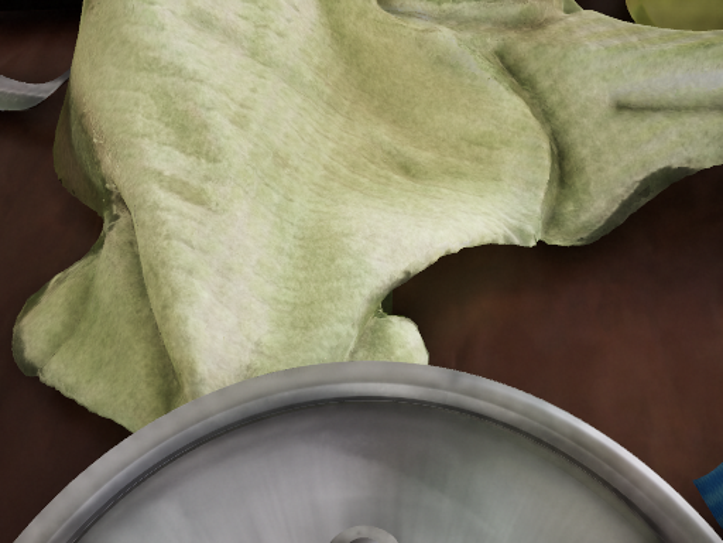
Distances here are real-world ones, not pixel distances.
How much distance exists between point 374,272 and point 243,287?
45 mm

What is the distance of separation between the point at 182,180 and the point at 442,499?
0.465ft

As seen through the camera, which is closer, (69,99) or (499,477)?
(499,477)

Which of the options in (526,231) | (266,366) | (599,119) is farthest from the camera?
(599,119)

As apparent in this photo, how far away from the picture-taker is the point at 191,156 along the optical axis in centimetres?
25.8

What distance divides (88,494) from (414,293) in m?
0.165

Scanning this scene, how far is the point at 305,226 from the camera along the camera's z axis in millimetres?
262

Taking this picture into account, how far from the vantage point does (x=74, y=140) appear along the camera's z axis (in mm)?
293

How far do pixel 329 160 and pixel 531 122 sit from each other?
0.092 meters

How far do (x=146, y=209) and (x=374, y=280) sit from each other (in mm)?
80

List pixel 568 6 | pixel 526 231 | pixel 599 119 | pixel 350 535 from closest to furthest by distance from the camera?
pixel 350 535
pixel 526 231
pixel 599 119
pixel 568 6

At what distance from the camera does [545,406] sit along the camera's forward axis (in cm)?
18.6

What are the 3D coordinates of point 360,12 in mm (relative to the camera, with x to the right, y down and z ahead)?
(0, -115, 322)

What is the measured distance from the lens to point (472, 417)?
18.9cm

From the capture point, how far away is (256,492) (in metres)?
0.175

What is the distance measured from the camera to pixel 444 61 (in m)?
0.329

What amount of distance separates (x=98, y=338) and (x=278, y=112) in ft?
0.356

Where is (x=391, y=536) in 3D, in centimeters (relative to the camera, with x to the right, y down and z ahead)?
(0.7, 6.1, 16.7)

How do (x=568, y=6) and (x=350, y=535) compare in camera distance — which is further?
(x=568, y=6)

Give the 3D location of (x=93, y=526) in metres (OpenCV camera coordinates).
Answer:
(-0.064, 0.061, 0.174)

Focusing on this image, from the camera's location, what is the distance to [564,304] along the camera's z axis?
302 millimetres

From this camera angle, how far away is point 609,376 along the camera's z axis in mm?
284

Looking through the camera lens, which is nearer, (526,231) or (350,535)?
(350,535)
